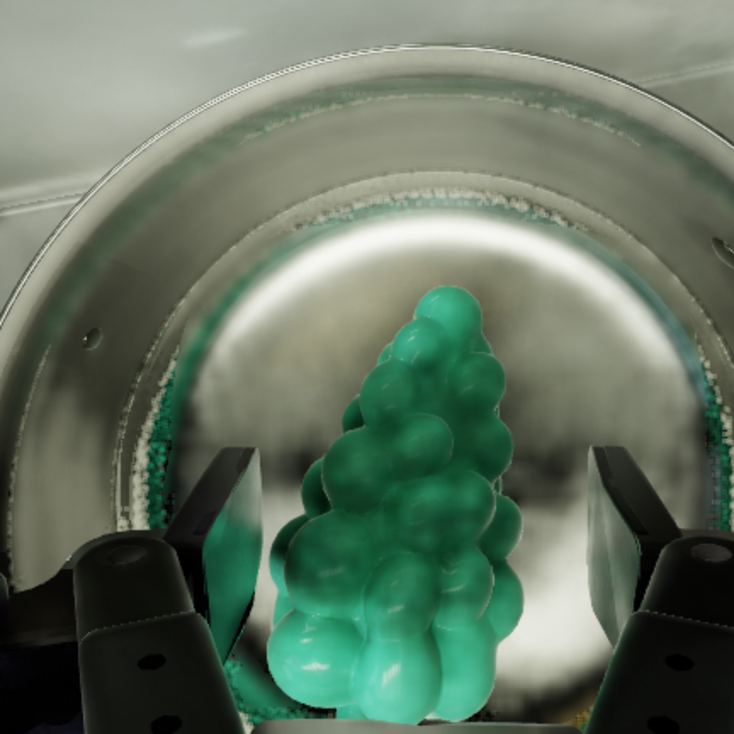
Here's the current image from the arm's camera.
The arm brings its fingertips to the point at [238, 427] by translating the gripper 37 millimeters left, 4 millimeters up and 26 millimeters forward.
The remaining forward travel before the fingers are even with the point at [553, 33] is 23 millimeters.
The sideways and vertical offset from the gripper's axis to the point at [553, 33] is 23 millimeters right and 79 millimeters up.
